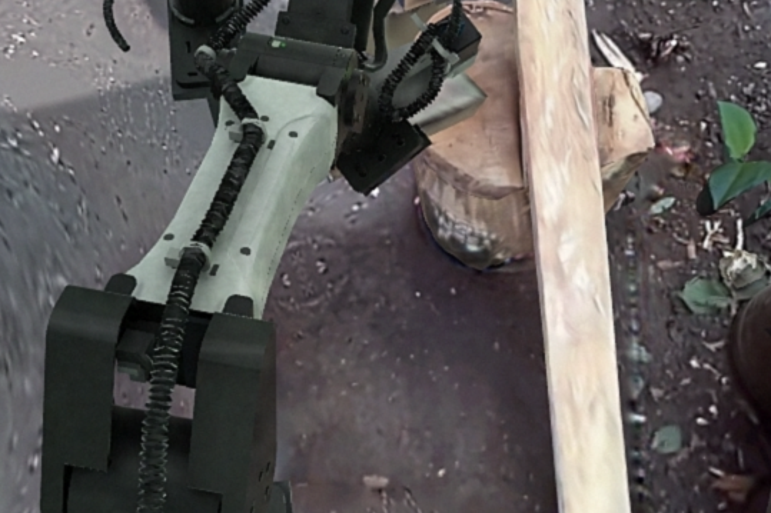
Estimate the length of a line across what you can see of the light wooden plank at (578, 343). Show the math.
True size ≈ 7.3 cm
Endpoints: (543, 347), (614, 340)
Size in pixels = sqrt((614 - 543)^2 + (347 - 340)^2) = 71 px
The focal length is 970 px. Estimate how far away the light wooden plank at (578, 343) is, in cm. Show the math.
Depth = focal length * true size / size in pixels = 970 * 7.3 / 71 = 99.7 cm
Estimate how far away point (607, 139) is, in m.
1.001
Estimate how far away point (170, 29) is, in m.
1.021
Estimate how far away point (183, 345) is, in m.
0.422
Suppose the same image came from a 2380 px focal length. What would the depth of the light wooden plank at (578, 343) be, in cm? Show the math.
Depth = focal length * true size / size in pixels = 2380 * 7.3 / 71 = 244.7 cm
